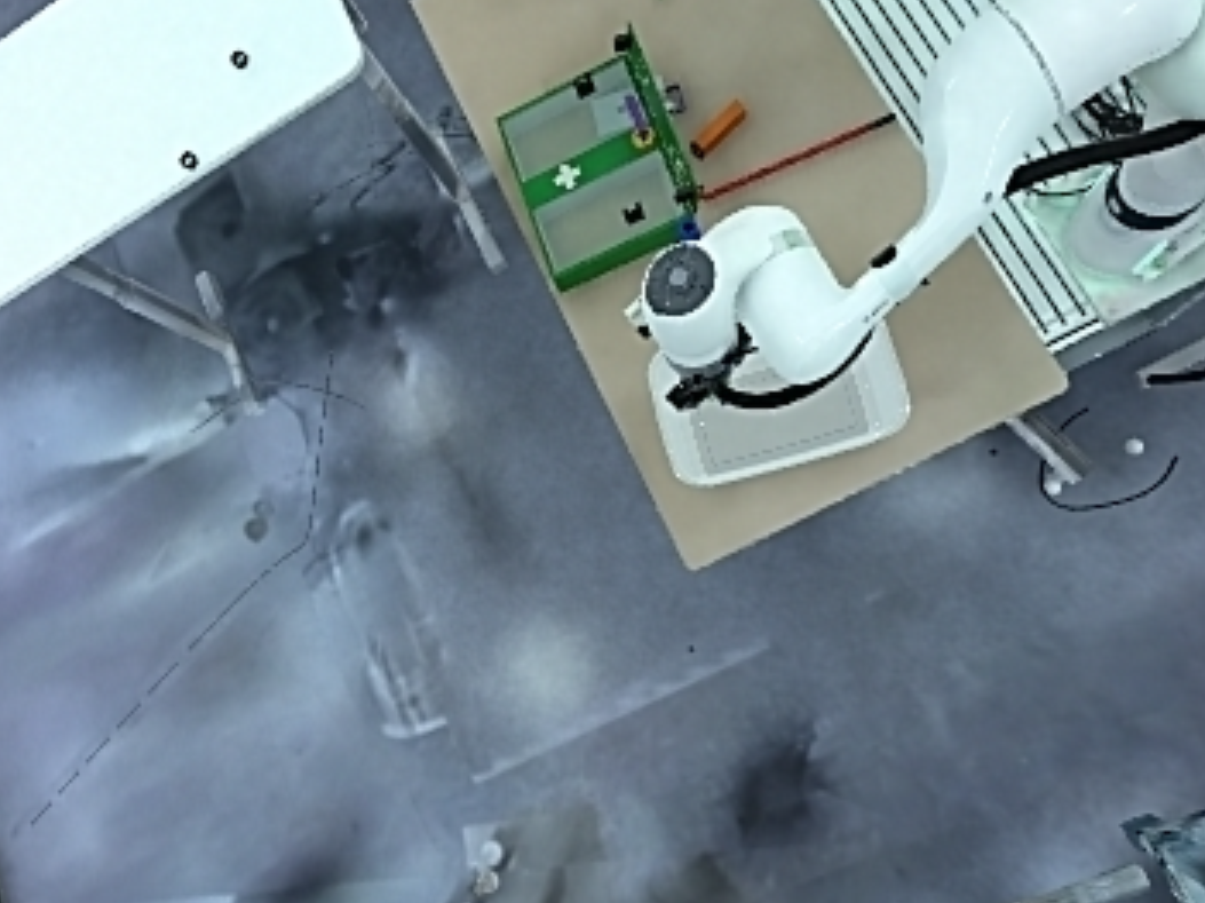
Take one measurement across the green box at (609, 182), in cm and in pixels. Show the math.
Physical size: about 32.7 cm
Edges: (569, 82), (639, 257)
Size in the image = sqrt((639 - 569)^2 + (257 - 82)^2) = 188 px
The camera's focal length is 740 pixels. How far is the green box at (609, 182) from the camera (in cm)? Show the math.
Distance from the camera = focal length * physical size / size in the image = 740 * 32.7 / 188 = 128.7 cm
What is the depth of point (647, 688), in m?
2.009
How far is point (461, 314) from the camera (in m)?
2.274
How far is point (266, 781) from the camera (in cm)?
225.1
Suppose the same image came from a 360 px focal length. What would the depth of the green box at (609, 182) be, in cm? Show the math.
Distance from the camera = focal length * physical size / size in the image = 360 * 32.7 / 188 = 62.6 cm
